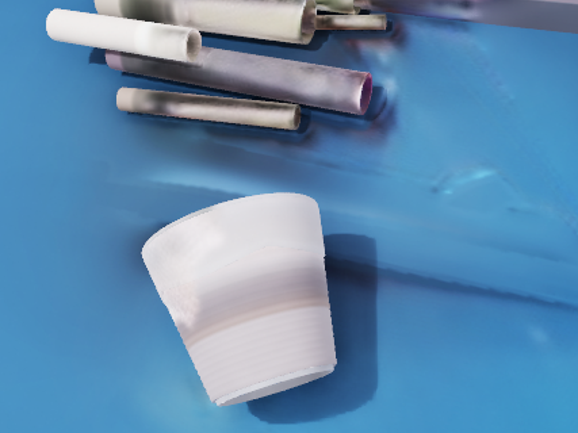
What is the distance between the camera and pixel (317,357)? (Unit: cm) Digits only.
27.4

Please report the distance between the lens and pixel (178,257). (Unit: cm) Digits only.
27.5

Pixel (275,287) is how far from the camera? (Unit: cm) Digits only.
27.1

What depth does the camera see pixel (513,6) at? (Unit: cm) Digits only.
35.7

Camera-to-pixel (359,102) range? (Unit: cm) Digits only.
35.3

